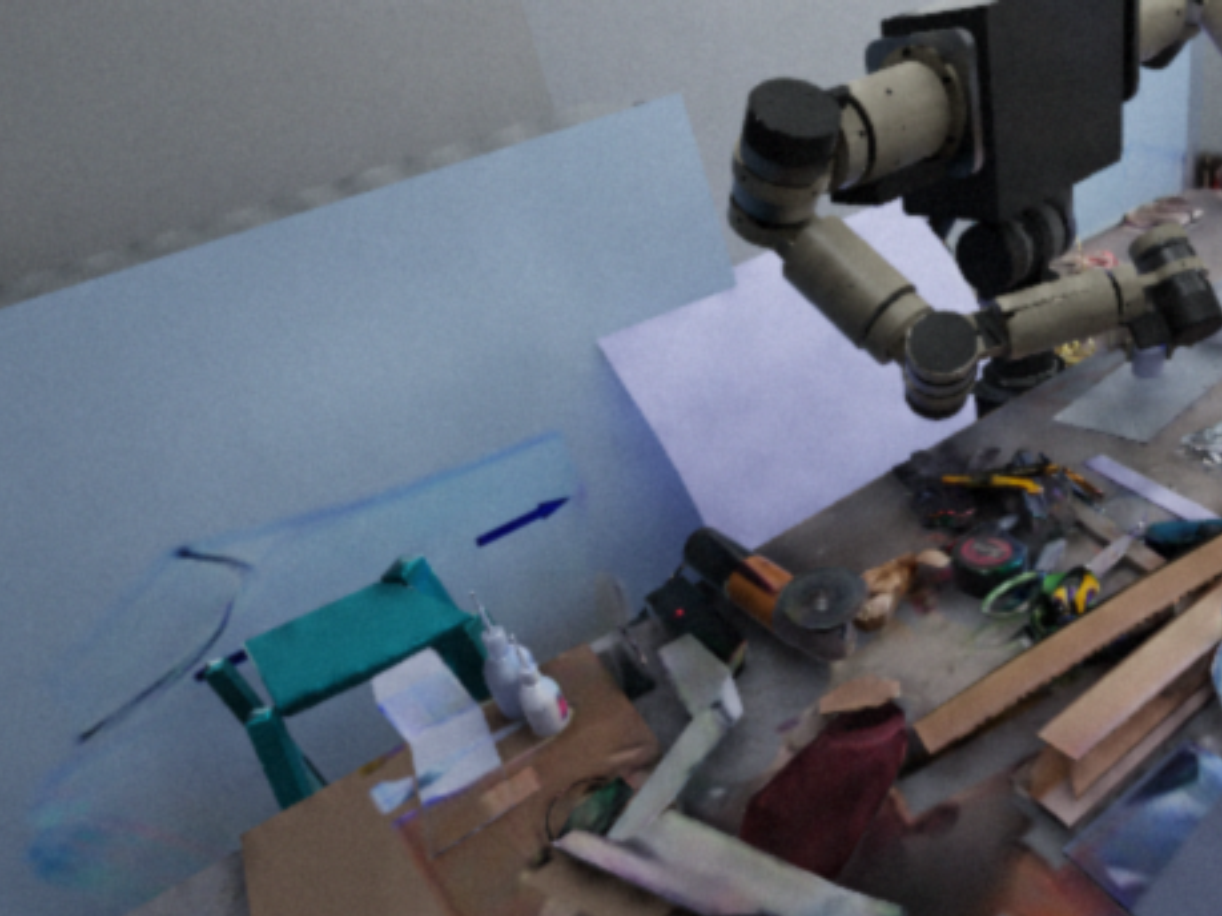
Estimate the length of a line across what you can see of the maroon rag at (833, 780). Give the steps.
Actual span: about 9.2 cm
Edges: (791, 756), (880, 808)
Apparent span = sqrt((880 - 791)^2 + (808 - 756)^2) = 103 px
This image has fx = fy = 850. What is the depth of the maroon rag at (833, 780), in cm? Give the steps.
Depth = focal length * actual span / apparent span = 850 * 9.2 / 103 = 75.9 cm
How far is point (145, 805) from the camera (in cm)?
158.6
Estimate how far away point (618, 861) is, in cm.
71.3
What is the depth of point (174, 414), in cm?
147.3
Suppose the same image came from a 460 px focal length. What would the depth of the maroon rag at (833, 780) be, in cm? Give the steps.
Depth = focal length * actual span / apparent span = 460 * 9.2 / 103 = 41.1 cm
